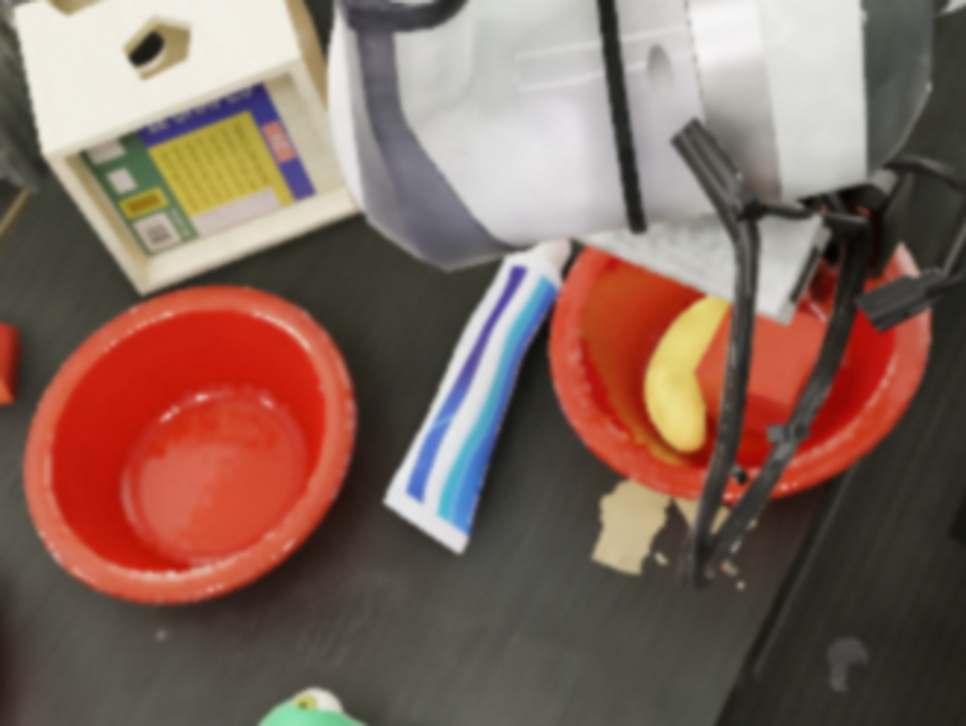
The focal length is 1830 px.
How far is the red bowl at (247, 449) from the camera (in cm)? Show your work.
Physical span ≈ 17.7 cm
Edge pixels: (67, 567), (315, 319)
Span in the image = √((315 - 67)² + (567 - 319)²) = 351 px
Distance = focal length × physical span / span in the image = 1830 × 17.7 / 351 = 92.3 cm
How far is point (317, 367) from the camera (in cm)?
92.0
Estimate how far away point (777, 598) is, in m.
0.851
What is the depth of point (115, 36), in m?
0.939
